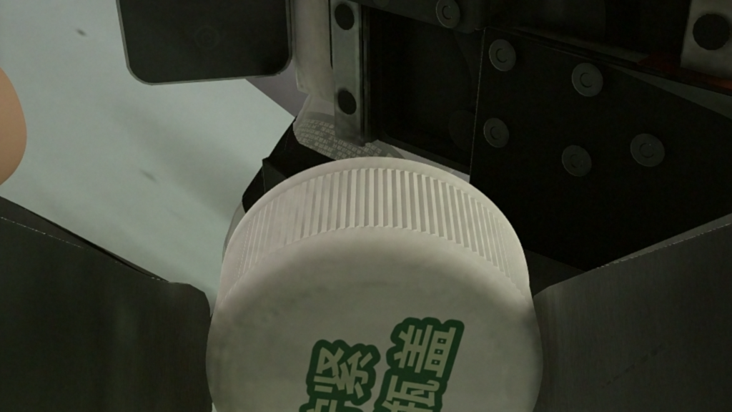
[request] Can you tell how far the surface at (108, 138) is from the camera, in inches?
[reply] Approx. 18.2 in.
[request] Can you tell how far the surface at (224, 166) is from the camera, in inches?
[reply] Approx. 19.9 in.
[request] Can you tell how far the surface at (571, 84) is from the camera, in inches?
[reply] Approx. 5.8 in.
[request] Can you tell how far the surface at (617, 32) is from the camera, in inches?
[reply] Approx. 6.3 in.
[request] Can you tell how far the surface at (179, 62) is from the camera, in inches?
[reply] Approx. 8.4 in.
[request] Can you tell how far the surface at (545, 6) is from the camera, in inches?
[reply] Approx. 6.3 in.
